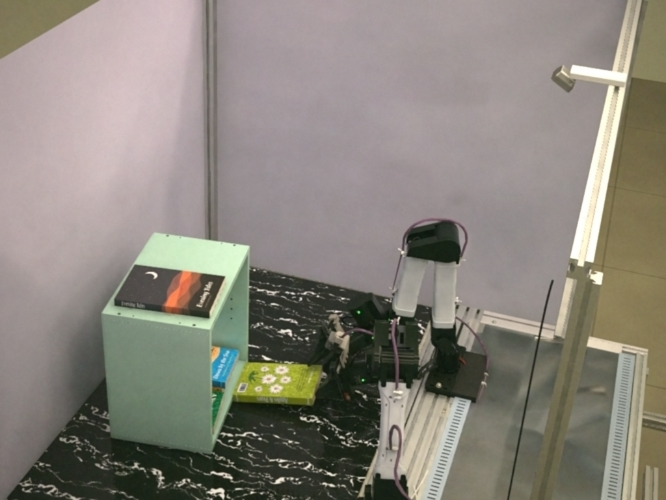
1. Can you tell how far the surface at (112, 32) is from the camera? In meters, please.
2.24
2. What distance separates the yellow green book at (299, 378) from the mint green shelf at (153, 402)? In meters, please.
0.39
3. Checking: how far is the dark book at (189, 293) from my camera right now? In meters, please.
2.23
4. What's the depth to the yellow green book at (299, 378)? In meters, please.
2.52
